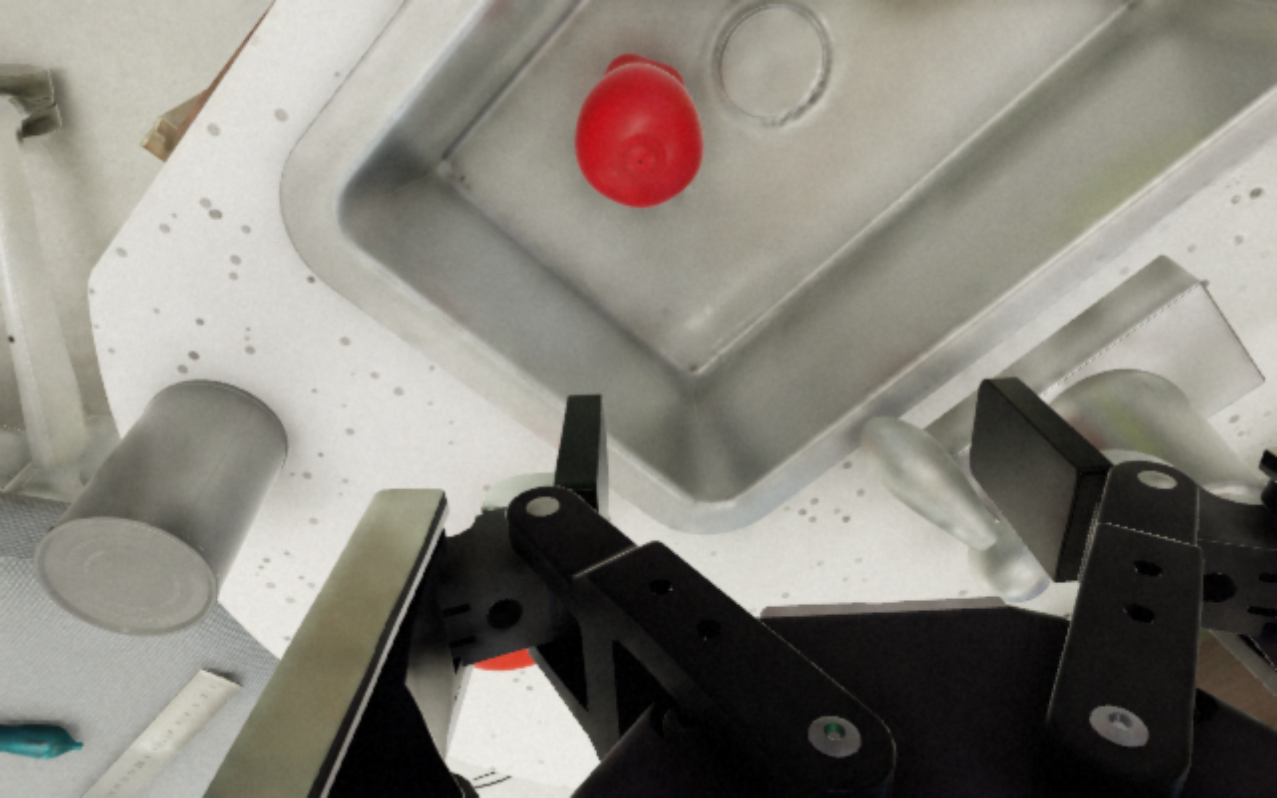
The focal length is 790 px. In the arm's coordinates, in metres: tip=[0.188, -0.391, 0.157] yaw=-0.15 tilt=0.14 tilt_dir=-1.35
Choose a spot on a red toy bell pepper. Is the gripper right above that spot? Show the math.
Red toy bell pepper: pixel (641, 154)
Going straight down, the gripper lands at: (702, 188)
Error right in the picture ≈ -0.024 m
Error up in the picture ≈ 0.028 m
Picture right, in the arm's axes = (cos(yaw), sin(yaw)) = (cos(-0.15), sin(-0.15)) = (0.989, -0.149)
Picture up, in the arm's axes = (-sin(yaw), cos(yaw)) = (0.149, 0.989)
Move = error right * picture right + error up * picture up = -0.024 * (0.989, -0.149) + 0.028 * (0.149, 0.989) = (-0.020, 0.031) m
New position = tip + move = (0.188, -0.391) + (-0.020, 0.031) = (0.168, -0.360) m
Distance to move = sqrt((-0.020)^2 + 0.031^2) = 0.037 m
Lined up (within 0.02 m)? 0.037 >= 0.02, so no
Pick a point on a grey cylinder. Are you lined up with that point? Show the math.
Grey cylinder: pixel (190, 509)
Going straight down, the gripper lands at: (702, 188)
Error right in the picture ≈ -0.147 m
Error up in the picture ≈ -0.033 m
Picture right, in the arm's axes = (cos(yaw), sin(yaw)) = (cos(-0.15), sin(-0.15)) = (0.989, -0.149)
Picture up, in the arm's axes = (-sin(yaw), cos(yaw)) = (0.149, 0.989)
Move = error right * picture right + error up * picture up = -0.147 * (0.989, -0.149) + (-0.033) * (0.149, 0.989) = (-0.150, -0.011) m
New position = tip + move = (0.188, -0.391) + (-0.150, -0.011) = (0.038, -0.402) m
Distance to move = sqrt((-0.150)^2 + (-0.011)^2) = 0.150 m
Lined up (within 0.02 m)? 0.150 >= 0.02, so no
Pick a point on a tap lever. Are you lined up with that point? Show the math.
Tap lever: pixel (926, 491)
Going straight down, the gripper lands at: (702, 188)
Error right in the picture ≈ 0.053 m
Error up in the picture ≈ -0.061 m
Picture right, in the arm's axes = (cos(yaw), sin(yaw)) = (cos(-0.15), sin(-0.15)) = (0.989, -0.149)
Picture up, in the arm's axes = (-sin(yaw), cos(yaw)) = (0.149, 0.989)
Move = error right * picture right + error up * picture up = 0.053 * (0.989, -0.149) + (-0.061) * (0.149, 0.989) = (0.043, -0.068) m
New position = tip + move = (0.188, -0.391) + (0.043, -0.068) = (0.231, -0.459) m
Distance to move = sqrt(0.043^2 + (-0.068)^2) = 0.080 m
Lined up (within 0.02 m)? 0.080 >= 0.02, so no
